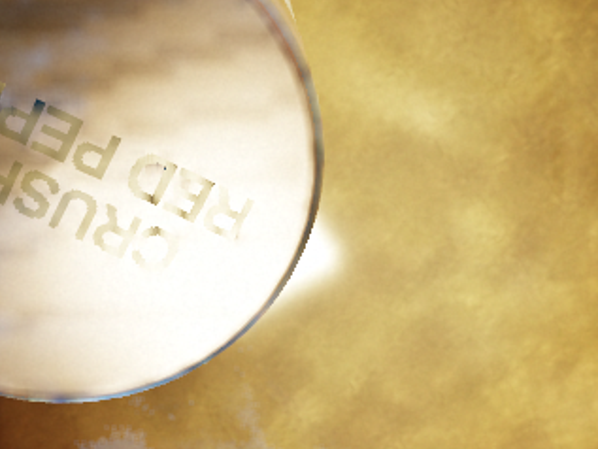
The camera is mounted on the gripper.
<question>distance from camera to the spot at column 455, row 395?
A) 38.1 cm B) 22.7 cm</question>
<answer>B) 22.7 cm</answer>
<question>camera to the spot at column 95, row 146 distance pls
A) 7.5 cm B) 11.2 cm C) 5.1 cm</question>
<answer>B) 11.2 cm</answer>
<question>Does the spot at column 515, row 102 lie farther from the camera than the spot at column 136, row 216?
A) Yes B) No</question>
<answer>A) Yes</answer>
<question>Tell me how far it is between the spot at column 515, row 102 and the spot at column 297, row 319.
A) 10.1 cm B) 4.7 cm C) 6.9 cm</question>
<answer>B) 4.7 cm</answer>
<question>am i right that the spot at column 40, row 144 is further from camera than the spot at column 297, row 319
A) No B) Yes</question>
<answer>A) No</answer>
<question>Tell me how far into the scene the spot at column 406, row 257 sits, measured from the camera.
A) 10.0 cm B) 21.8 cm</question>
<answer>B) 21.8 cm</answer>
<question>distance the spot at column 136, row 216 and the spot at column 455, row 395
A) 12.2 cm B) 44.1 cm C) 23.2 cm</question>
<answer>A) 12.2 cm</answer>
